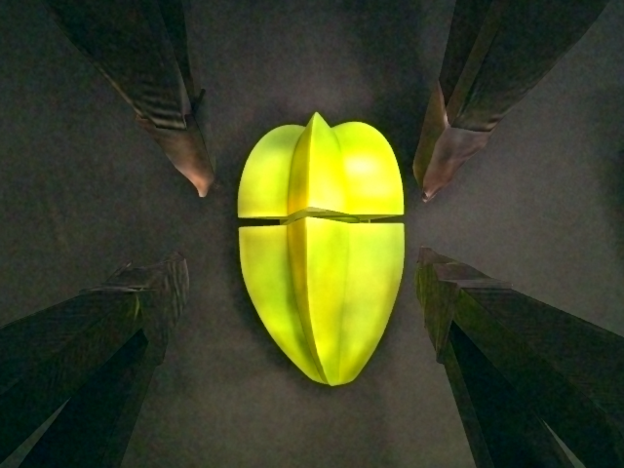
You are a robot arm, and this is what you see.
<question>Estimate depth: the green toy star fruit at pixel <330, 174>.</question>
<answer>I'd say 4.7 inches.</answer>
<question>distance camera the spot at <599, 130></question>
<answer>Approximately 6.3 inches.</answer>
<question>the spot at <493, 121> or the spot at <469, 389> nearer to camera</question>
<answer>That's the spot at <469, 389>.</answer>
<question>Camera distance of the spot at <239, 371>?</question>
<answer>6.0 inches.</answer>
<question>Measure how far the spot at <84, 15> and the green toy star fruit at pixel <330, 174> are from each other.</question>
<answer>About 2.6 inches apart.</answer>
